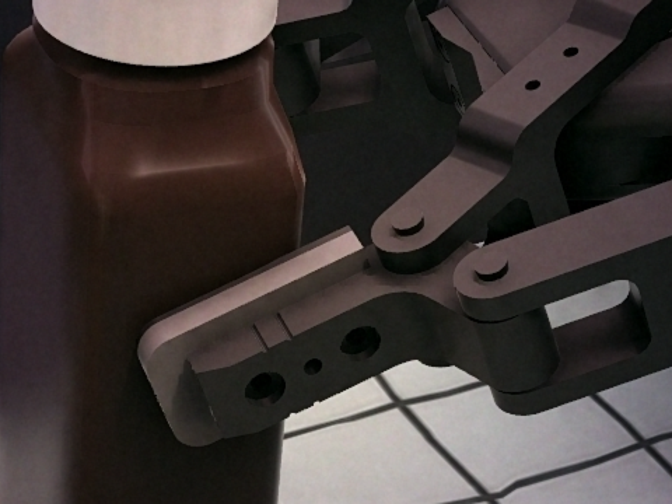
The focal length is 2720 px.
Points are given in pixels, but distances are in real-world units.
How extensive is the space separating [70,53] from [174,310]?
0.04m

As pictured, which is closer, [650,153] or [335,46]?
[650,153]

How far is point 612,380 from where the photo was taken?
405 millimetres

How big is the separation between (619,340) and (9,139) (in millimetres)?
105

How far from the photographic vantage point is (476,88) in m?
0.45

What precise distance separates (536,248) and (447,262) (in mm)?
17

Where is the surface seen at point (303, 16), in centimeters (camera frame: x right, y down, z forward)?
(-0.6, -4.0, 46.1)

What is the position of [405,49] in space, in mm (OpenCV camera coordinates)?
(12, -34, 463)

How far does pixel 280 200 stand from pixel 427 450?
23.3cm

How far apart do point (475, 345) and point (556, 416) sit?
25.2 cm

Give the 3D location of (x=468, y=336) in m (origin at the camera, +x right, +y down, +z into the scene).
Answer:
(0.019, 0.012, 0.401)

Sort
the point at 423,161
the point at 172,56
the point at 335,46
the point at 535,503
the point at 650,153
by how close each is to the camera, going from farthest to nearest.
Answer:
1. the point at 423,161
2. the point at 535,503
3. the point at 335,46
4. the point at 650,153
5. the point at 172,56

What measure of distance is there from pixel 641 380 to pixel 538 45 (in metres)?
0.24

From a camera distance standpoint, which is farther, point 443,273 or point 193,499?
point 193,499

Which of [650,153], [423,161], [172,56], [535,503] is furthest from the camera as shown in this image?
[423,161]

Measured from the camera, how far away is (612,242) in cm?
39.3

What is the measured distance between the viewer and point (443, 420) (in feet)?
2.11

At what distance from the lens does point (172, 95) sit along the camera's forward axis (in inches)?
15.89

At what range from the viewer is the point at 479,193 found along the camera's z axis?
0.41 m

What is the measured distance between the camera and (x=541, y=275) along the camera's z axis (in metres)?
0.39

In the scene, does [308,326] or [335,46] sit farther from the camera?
[335,46]

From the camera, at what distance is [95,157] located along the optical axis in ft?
1.32

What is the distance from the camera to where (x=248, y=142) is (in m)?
0.41
